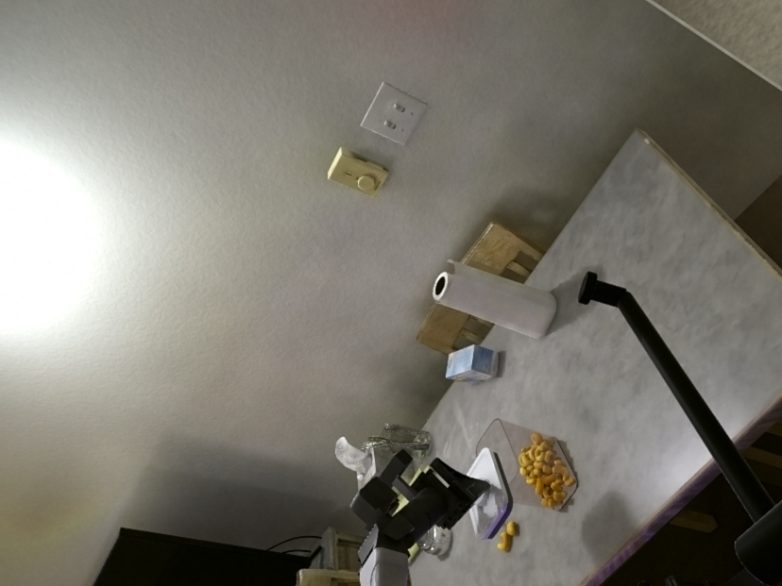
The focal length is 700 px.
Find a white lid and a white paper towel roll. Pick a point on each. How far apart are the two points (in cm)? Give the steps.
White lid: pixel (487, 524), depth: about 121.6 cm
White paper towel roll: pixel (474, 283), depth: about 152.0 cm
Offset in the image plane: about 43.8 cm
Depth offset = 152.0 - 121.6 = 30.4 cm
Distance = sqrt(offset in the image plane^2 + depth offset^2) = sqrt(43.8^2 + 30.4^2) = 53.3 cm
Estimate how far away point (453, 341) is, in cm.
192.5
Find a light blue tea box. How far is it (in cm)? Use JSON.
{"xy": [474, 358], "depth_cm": 173.6}
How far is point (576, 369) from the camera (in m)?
1.488
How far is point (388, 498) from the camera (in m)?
1.129
